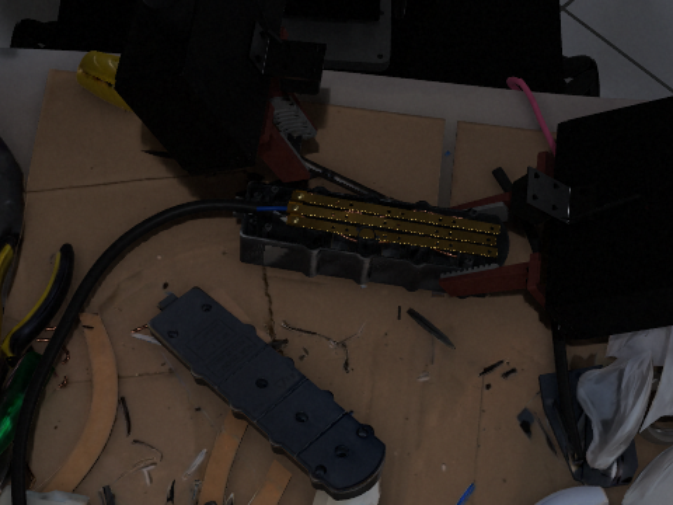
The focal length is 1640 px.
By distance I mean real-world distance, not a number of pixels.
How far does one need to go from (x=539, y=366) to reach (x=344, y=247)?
0.499 ft

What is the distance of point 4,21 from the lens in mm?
2152

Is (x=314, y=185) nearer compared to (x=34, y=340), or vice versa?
(x=34, y=340)

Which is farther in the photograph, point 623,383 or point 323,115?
point 323,115

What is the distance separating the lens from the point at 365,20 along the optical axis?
1.788m

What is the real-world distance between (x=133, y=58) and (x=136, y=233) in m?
0.189

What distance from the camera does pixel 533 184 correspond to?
3.293ft

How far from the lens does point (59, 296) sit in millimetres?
1047

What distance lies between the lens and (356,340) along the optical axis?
1.062 meters

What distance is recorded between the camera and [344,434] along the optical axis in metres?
1.000

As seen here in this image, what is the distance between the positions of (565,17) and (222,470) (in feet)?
4.419

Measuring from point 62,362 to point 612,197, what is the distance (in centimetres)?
36.0

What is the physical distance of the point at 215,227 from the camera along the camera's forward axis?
1099 millimetres

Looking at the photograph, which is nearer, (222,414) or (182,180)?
(222,414)

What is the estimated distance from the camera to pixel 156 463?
1.010 meters

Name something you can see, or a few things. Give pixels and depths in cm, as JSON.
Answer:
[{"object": "brass contact strips", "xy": [466, 246], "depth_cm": 105.4}, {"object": "dark grey housing cover", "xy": [289, 400], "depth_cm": 101.0}, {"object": "curved tan strip", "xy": [103, 366], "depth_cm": 103.7}]

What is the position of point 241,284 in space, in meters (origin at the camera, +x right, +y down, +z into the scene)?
(-0.062, 0.021, 1.078)

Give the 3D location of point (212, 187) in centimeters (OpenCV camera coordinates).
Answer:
(-8.4, -4.4, 111.5)
